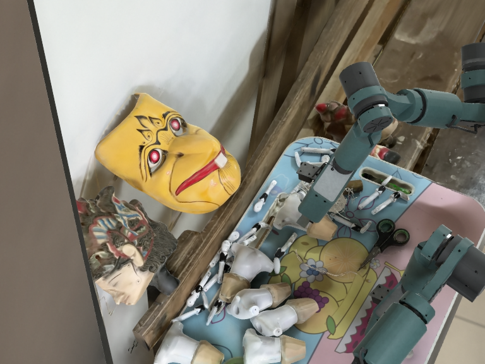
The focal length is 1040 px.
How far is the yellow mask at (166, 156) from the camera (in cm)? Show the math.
True size ~ 22.5 cm
Edges: (118, 124), (227, 198)
Size in pixels = sqrt((227 - 118)**2 + (198 - 124)**2) = 132 px
Distance from the camera = focal length * true size / size in pixels = 1040 * 22.5 / 132 = 177.3 cm
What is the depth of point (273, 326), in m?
1.663
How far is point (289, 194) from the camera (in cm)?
188.4
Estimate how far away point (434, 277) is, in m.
1.416
